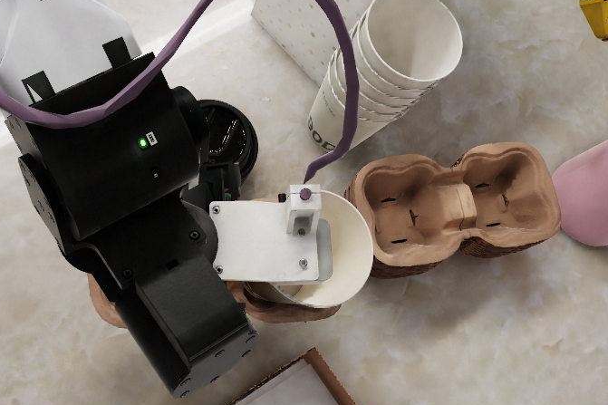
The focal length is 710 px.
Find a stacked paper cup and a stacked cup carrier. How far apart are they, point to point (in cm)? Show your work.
Stacked paper cup: pixel (403, 19), depth: about 63.4 cm
Stacked cup carrier: pixel (449, 207), depth: about 67.9 cm
Gap across the image: about 17.2 cm
Depth gap = 67.9 - 63.4 = 4.5 cm
Distance = sqrt(gap across the image^2 + depth gap^2) = sqrt(17.2^2 + 4.5^2) = 17.8 cm
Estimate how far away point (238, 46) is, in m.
0.764
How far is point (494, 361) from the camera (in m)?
0.739
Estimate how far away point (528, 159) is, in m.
0.718
